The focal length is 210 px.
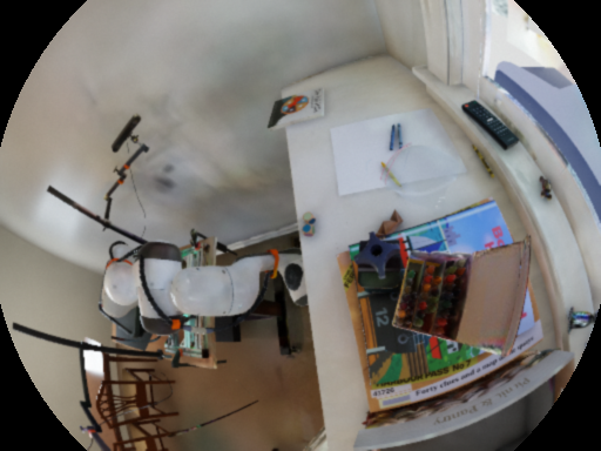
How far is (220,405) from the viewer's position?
4.313 feet

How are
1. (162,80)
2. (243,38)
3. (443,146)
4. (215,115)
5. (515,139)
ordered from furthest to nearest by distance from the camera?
1. (215,115)
2. (162,80)
3. (243,38)
4. (443,146)
5. (515,139)

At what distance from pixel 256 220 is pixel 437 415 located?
1559 mm

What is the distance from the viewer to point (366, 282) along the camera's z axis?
8.45 inches

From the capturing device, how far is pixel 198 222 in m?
1.517

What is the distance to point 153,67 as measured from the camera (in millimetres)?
519

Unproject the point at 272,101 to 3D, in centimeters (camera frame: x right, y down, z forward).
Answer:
(-11.5, -51.8, 78.7)

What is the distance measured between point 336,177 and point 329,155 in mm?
72

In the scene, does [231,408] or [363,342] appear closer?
[363,342]

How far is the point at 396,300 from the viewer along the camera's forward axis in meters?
0.253

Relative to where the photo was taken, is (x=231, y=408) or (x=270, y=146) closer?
(x=270, y=146)

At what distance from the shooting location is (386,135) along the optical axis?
17.40 inches

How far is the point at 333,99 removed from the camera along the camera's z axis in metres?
0.578

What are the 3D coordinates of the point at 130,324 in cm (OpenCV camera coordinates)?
(-73.2, 42.8, 64.8)

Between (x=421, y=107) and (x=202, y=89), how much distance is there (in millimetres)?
784

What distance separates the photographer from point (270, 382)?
1.287m

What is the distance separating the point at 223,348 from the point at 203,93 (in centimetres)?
182.1
